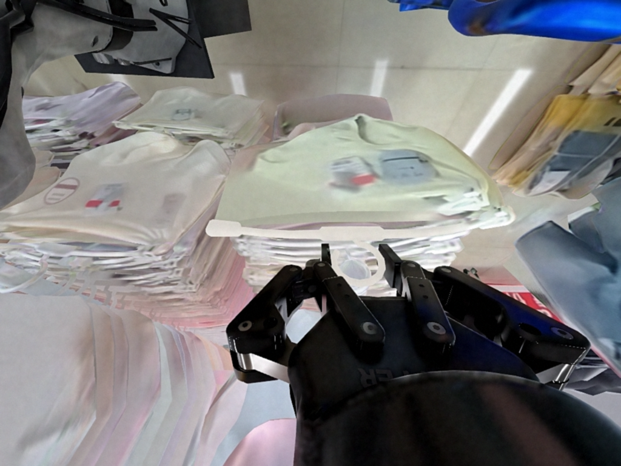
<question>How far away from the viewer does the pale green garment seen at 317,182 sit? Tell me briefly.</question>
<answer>I'd say 219 mm.</answer>
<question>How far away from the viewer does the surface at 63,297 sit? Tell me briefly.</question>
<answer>I'd say 225 mm.</answer>
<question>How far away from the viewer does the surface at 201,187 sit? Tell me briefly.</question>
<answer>I'd say 311 mm.</answer>
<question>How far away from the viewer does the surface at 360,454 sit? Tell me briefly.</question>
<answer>I'd say 30 mm.</answer>
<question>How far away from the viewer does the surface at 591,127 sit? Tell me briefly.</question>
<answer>I'd say 737 mm.</answer>
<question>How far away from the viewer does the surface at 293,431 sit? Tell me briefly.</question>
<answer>I'd say 136 mm.</answer>
